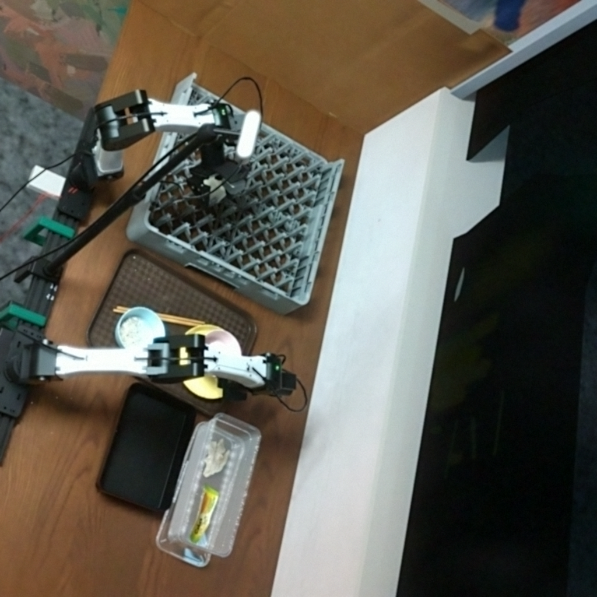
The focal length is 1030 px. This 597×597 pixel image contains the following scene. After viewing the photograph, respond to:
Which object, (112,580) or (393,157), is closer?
(112,580)

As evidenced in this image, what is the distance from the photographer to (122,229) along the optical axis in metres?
2.553

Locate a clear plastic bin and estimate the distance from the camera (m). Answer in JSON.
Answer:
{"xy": [248, 442], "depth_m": 2.528}

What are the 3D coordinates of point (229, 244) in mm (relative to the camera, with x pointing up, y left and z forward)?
(141, 179, 2696)

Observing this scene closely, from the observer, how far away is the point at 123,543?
7.740 feet

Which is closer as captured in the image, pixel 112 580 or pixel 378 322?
pixel 112 580

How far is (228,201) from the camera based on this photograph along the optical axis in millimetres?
2730

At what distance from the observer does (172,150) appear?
1772 mm

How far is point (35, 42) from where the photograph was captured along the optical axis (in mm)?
3091

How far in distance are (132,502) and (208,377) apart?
0.368 m

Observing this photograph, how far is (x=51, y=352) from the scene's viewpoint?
2.189 m

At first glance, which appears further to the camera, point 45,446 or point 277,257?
point 277,257

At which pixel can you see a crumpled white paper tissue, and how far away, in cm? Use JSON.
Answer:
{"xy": [214, 451], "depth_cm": 250.8}

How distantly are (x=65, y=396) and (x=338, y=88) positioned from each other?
1165 mm

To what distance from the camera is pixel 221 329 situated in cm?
260.5

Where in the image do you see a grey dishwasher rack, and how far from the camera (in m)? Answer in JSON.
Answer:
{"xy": [255, 289], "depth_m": 2.650}

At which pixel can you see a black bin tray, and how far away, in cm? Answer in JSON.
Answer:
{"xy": [149, 483], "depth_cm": 242.5}

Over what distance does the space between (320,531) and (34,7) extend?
1.675m

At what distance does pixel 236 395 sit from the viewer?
2456 millimetres

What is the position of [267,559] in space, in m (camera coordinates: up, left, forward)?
(-0.647, 0.076, 2.550)

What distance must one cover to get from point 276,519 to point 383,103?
1188 millimetres

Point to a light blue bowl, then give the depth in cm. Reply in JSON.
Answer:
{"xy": [150, 321], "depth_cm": 250.9}
